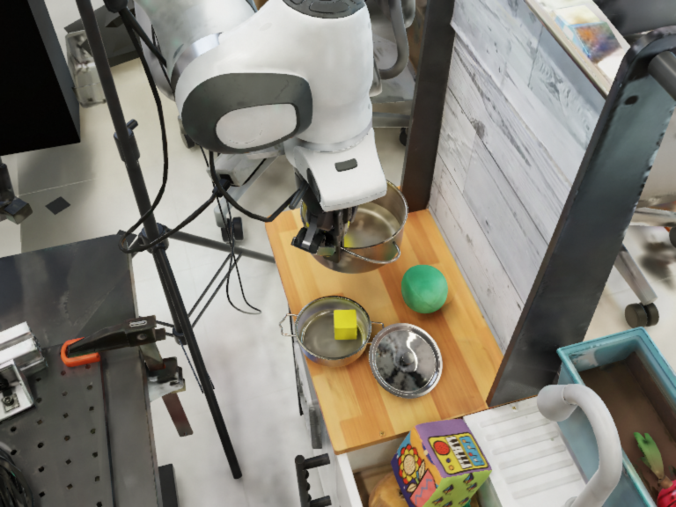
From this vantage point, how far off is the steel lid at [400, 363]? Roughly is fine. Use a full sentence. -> The camera is separated from the steel lid at [400, 363] by 89 centimetres.
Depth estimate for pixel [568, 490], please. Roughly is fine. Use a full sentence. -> The distance from the camera to pixel [568, 490] is 80 centimetres.
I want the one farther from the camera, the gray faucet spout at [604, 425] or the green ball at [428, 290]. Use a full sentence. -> Of the gray faucet spout at [604, 425] and the green ball at [428, 290], the camera is farther from the green ball.
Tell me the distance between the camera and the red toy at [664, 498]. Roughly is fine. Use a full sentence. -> The red toy at [664, 498] sits 64 centimetres from the camera.
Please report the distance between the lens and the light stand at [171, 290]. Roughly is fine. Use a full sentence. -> Looking through the camera, the light stand at [171, 290] is about 129 centimetres away.
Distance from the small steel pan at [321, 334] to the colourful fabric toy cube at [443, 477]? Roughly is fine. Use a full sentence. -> The colourful fabric toy cube at [443, 477] and the small steel pan at [321, 334] sit about 25 centimetres from each other.
